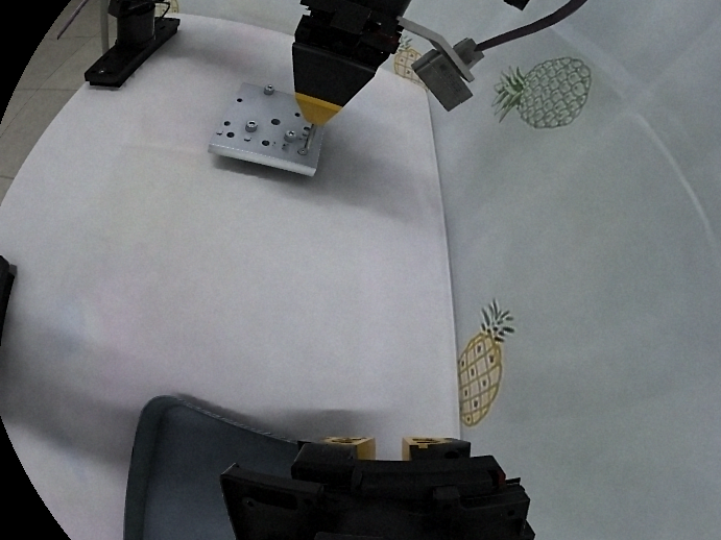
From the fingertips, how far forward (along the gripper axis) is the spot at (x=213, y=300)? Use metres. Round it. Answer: It's 0.06 meters.
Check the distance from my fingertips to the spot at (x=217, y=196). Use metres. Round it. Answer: Roughly 0.28 meters.
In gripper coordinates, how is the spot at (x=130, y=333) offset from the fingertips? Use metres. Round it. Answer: 0.22 meters left, 0.06 meters up and 0.01 meters forward in the hand's frame.
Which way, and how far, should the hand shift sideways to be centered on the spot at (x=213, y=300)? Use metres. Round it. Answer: 0.16 meters left.
